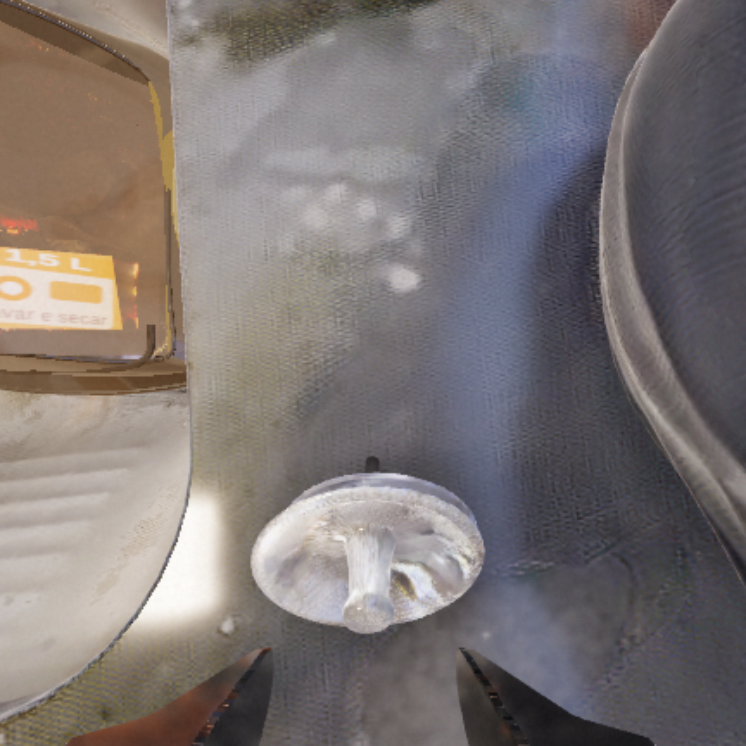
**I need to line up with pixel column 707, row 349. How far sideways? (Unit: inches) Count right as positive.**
3.0

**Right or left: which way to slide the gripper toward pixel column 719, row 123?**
right

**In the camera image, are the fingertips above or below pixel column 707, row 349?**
below

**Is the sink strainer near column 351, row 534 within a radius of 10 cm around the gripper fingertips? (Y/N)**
Y

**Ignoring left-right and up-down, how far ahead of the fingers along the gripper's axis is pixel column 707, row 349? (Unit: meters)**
0.028

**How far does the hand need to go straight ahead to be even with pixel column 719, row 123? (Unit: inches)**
0.8

